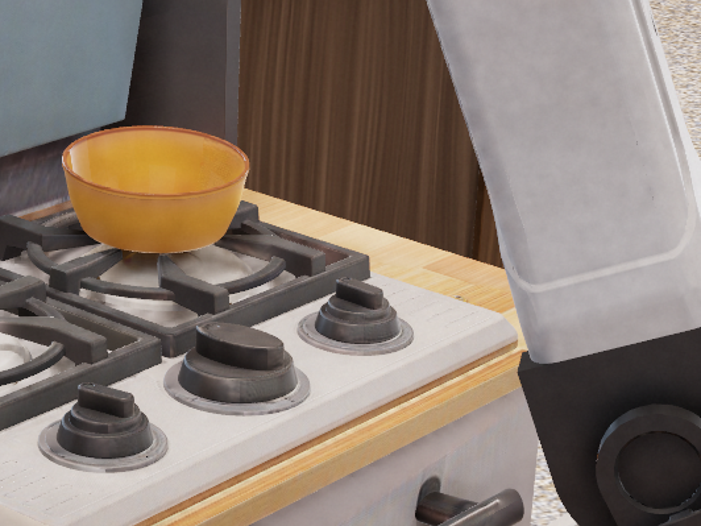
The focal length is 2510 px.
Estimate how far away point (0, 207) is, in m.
1.201
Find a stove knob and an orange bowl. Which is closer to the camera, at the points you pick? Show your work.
Stove knob: at (90, 422), depth ≈ 92.9 cm
Orange bowl: at (169, 207), depth ≈ 106.6 cm
Compare the depths: 92.9 < 106.6
Answer: stove knob
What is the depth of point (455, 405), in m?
1.039
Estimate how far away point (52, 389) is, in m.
0.970
